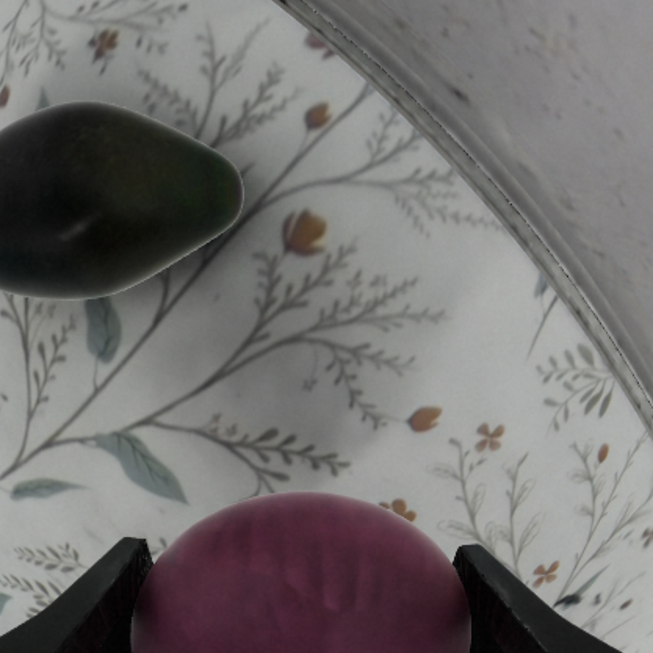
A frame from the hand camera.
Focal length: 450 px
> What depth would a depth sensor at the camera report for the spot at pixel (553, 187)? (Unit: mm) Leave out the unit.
198
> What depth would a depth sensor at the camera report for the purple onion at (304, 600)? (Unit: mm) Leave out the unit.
64
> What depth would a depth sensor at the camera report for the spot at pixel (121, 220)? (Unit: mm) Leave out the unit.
95
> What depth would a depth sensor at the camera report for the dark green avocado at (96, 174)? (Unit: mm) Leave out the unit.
89
